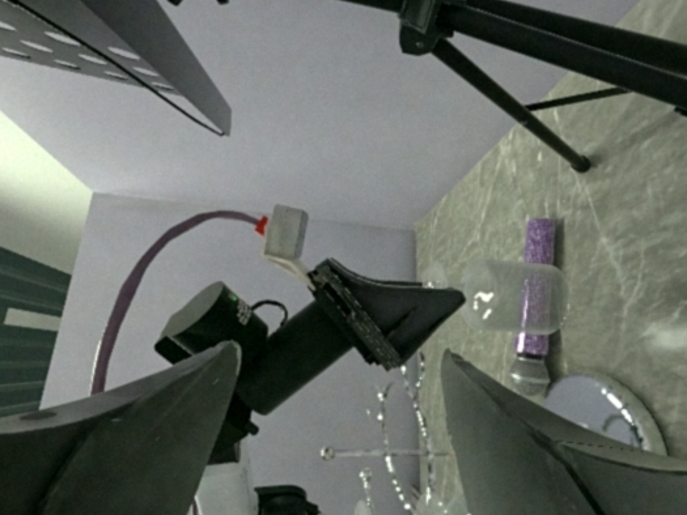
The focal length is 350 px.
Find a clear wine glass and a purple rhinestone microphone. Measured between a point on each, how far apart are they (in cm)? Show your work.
Clear wine glass: pixel (529, 301), depth ≈ 29.6 cm
Purple rhinestone microphone: pixel (531, 254), depth ≈ 47.1 cm
Difference in the image plane ≈ 10.5 cm
Depth difference = 47.1 − 29.6 = 17.5 cm
Distance = √(difference in the image plane² + depth difference²) = √(10.5² + 17.5²) = 20.4 cm
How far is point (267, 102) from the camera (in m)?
0.558
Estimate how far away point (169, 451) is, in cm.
9.3
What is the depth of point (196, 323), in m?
0.250
